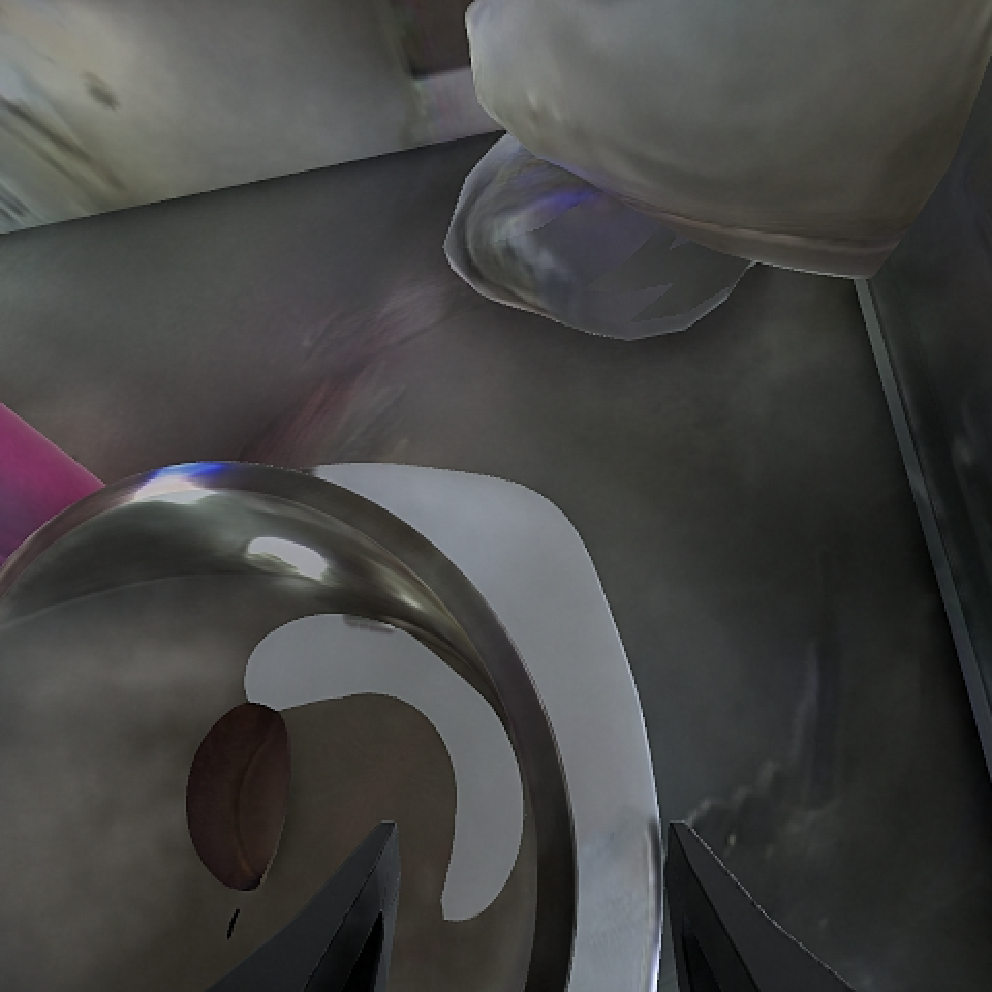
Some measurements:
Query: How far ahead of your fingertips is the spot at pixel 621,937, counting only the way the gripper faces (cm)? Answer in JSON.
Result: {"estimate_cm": 2}
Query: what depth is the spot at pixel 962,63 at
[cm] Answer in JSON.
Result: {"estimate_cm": 17}
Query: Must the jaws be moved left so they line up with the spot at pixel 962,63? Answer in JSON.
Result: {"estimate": false}
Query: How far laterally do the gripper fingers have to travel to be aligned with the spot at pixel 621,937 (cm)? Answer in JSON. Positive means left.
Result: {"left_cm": -2}
